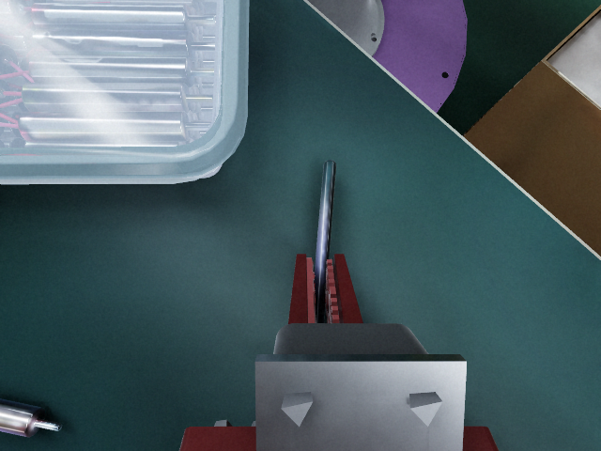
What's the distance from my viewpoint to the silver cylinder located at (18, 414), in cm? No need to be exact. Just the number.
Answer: 15
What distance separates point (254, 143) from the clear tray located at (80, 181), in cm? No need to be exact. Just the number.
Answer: 8
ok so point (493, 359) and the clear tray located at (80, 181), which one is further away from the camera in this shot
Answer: point (493, 359)
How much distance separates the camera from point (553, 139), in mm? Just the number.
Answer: 552
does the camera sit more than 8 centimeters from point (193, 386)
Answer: Yes
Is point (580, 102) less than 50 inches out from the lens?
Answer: Yes
